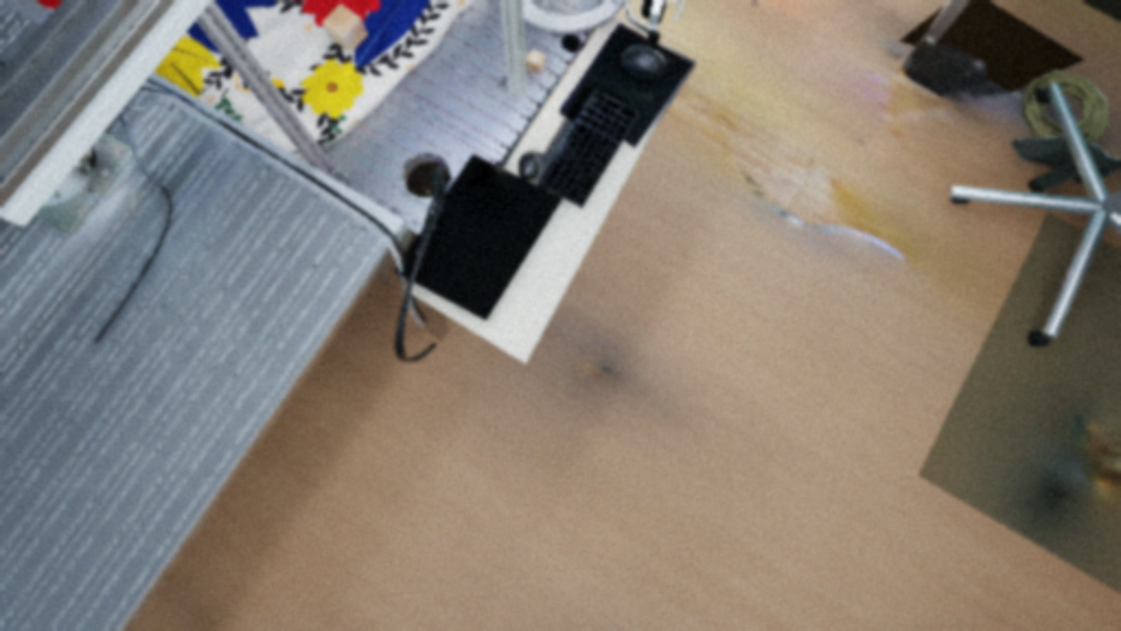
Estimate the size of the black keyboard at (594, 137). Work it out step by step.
True span ≈ 24.5 cm
Opposite edges: (558, 196), (617, 101)
Span in pixels = sqrt((617 - 558)^2 + (196 - 101)^2) = 112 px
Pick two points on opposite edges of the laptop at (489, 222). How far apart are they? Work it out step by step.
True span ≈ 29.6 cm
Opposite edges: (447, 299), (516, 175)
Span in pixels = sqrt((516 - 447)^2 + (299 - 175)^2) = 142 px
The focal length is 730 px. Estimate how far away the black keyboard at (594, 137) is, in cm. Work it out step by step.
Distance from the camera = focal length * true span / span in pixels = 730 * 24.5 / 112 = 159.7 cm
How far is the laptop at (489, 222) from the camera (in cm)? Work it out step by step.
Distance from the camera = focal length * true span / span in pixels = 730 * 29.6 / 142 = 152.2 cm
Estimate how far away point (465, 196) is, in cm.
149.1
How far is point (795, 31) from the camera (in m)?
2.437
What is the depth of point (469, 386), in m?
2.174
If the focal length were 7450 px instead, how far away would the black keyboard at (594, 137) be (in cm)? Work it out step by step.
Distance from the camera = focal length * true span / span in pixels = 7450 * 24.5 / 112 = 1629.7 cm
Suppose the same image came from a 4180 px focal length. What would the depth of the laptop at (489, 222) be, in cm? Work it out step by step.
Distance from the camera = focal length * true span / span in pixels = 4180 * 29.6 / 142 = 871.3 cm
